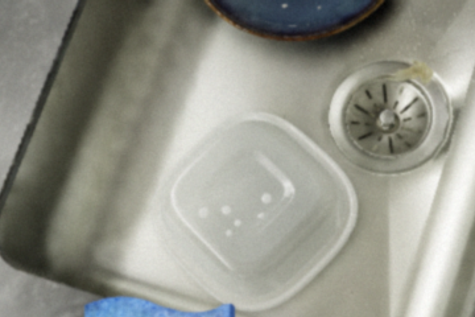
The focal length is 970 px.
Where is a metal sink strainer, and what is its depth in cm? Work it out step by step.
Position in the image: (393, 130)
Opposite edges: (346, 117), (430, 117)
Span in pixels = 430 − 346 = 84 px
True span ≈ 8.2 cm
Depth = focal length × true span / span in pixels = 970 × 8.2 / 84 = 94.7 cm
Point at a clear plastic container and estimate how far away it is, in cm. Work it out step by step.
Position in the image: (232, 223)
Opposite edges: (190, 276), (319, 146)
Span in pixels = √((319 − 190)² + (276 − 146)²) = 183 px
True span ≈ 17.6 cm
Depth = focal length × true span / span in pixels = 970 × 17.6 / 183 = 93.3 cm
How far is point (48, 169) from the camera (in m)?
0.89
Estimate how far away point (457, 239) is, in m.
0.90
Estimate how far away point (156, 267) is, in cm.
92.6
